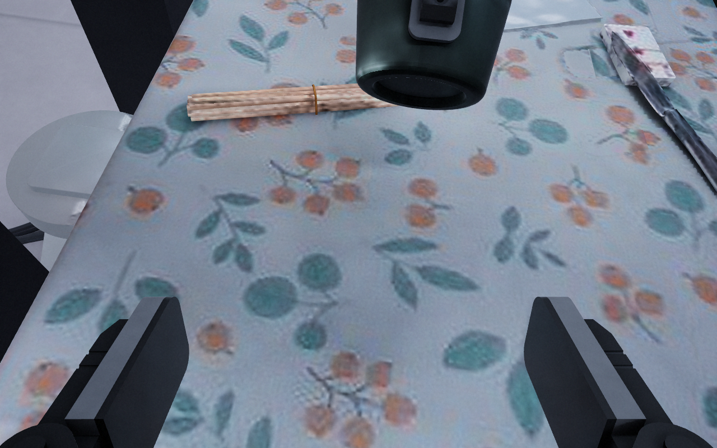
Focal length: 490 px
The knife located at (684, 132) lies roughly 43.6cm from the fingertips.
Seen from the wrist camera, the point at (222, 336) sits off the gripper axis vertically, at 13.1cm down.
The forward distance from the fingertips along the tool axis to the point at (582, 93) is 37.3cm.
Counting only the direction the gripper points, the point at (131, 164) is ahead of the jaw tips by 25.5cm.
